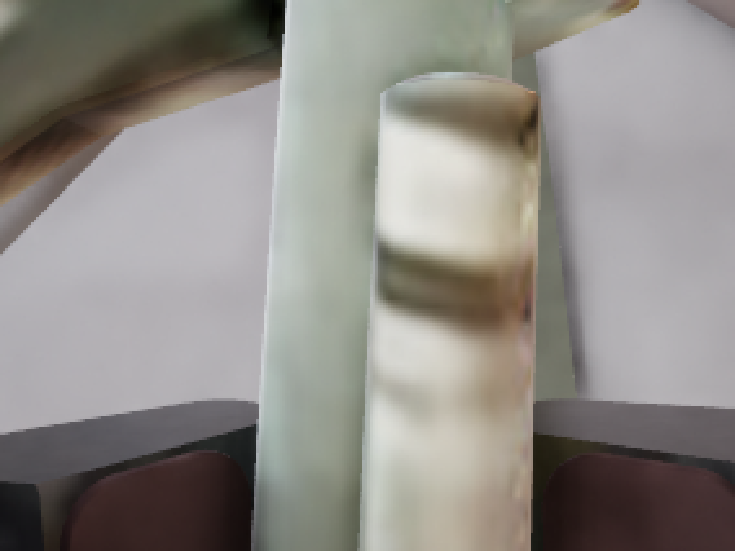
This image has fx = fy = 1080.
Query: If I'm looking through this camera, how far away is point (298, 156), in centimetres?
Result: roughly 16.1 cm
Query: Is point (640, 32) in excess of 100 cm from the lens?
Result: no
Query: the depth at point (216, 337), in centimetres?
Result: roughly 42.7 cm
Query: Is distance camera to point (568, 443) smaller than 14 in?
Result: yes
